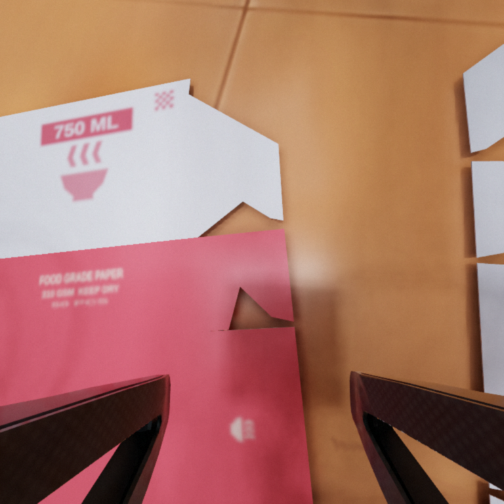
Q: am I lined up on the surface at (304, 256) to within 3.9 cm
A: No
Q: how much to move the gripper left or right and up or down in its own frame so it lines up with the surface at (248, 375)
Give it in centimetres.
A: The in-plane displacement from the gripper axis to the surface at (248, 375) amounts to 0.6 cm left and 2.1 cm down.
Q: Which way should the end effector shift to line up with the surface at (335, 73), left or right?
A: I'm going with right.
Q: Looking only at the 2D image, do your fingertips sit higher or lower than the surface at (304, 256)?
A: The fingertips are lower in the 2D image.
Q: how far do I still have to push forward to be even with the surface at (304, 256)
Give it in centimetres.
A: Still 6.1 cm.
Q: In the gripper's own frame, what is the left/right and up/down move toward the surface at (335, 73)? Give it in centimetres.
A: It's 5.6 cm right and 18.0 cm up in the gripper's frame.
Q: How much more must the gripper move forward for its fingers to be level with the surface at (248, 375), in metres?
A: The surface at (248, 375) is 0.057 m ahead.
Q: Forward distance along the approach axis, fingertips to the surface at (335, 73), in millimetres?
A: 63 mm along the approach axis.
